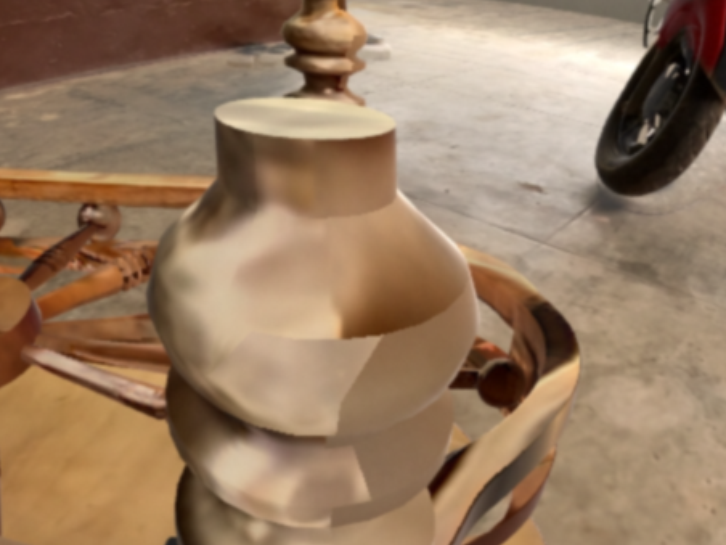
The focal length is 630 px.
Input: From this vantage point, how far off is the spot at pixel 114,278?
A. 102.9 cm B. 47.2 cm
Output: B.
Input: What's the depth to the spot at pixel 493,483?
A. 12.8 cm B. 50.8 cm C. 25.5 cm
Output: C.
Input: I'd like the distance from the camera to the spot at pixel 179,317.
A. 4.7 cm B. 9.6 cm C. 2.3 cm
Output: B.
Input: The spot at pixel 132,412 or the spot at pixel 252,304, which one's closer?
A. the spot at pixel 132,412 B. the spot at pixel 252,304
Output: B.
